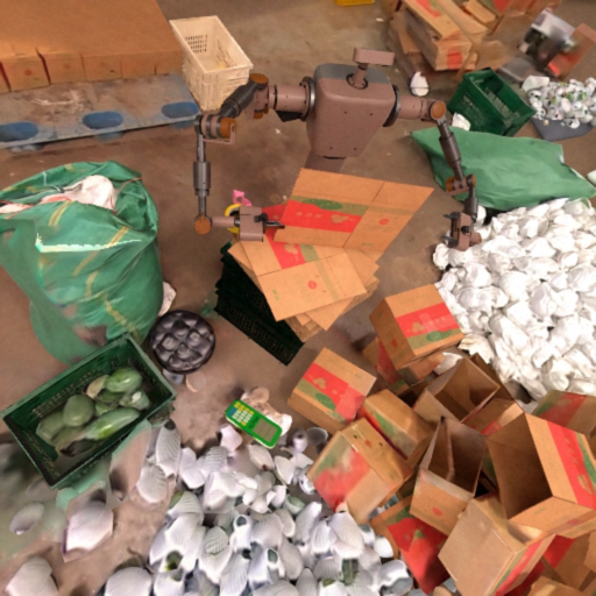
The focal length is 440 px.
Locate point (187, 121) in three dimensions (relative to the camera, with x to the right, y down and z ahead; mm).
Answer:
(-707, -1133, 2821)

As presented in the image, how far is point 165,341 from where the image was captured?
2.022 meters

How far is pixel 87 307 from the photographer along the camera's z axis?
1.755m

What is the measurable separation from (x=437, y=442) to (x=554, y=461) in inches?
21.18

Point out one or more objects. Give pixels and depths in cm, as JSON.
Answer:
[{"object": "netted mango", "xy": [265, 459], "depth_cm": 196.9}, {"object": "tilted carton", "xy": [540, 489], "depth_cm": 164.9}, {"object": "green plastic crate", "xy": [127, 346], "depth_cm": 196.0}]

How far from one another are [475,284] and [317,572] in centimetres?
176.5

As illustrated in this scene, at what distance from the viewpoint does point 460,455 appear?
6.242ft

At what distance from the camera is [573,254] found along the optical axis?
257.5 centimetres

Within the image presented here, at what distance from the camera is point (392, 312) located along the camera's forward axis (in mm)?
2038

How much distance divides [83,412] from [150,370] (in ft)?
1.043

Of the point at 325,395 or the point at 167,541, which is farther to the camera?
the point at 325,395

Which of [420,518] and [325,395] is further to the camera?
[325,395]

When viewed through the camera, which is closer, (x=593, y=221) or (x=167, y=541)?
(x=167, y=541)

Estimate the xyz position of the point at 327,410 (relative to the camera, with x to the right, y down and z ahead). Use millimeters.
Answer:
(136, 516, 2016)

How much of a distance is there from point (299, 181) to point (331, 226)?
0.934ft

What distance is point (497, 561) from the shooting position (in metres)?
1.465

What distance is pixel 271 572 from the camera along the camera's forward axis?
5.210 feet

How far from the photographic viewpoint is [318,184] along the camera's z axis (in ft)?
4.827
